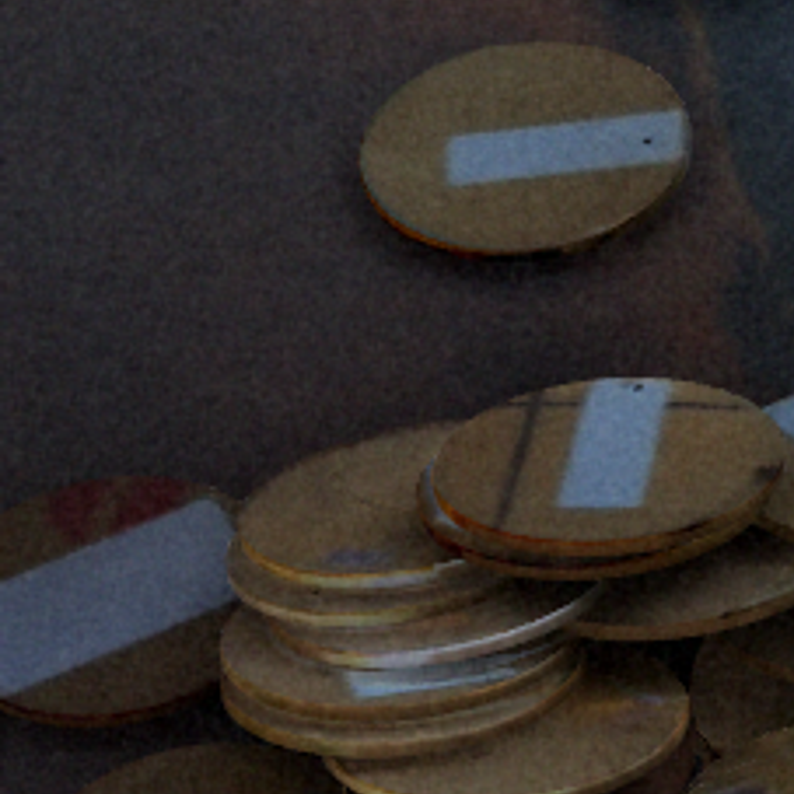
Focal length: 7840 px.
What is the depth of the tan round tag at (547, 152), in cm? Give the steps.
True span ≈ 5.1 cm
Edges: (361, 152), (691, 152)
Apparent span = 691 − 361 = 330 px
Depth = focal length × true span / apparent span = 7840 × 5.1 / 330 = 121.2 cm
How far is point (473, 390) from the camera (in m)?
1.16
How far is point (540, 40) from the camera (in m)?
1.22
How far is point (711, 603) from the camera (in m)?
1.09
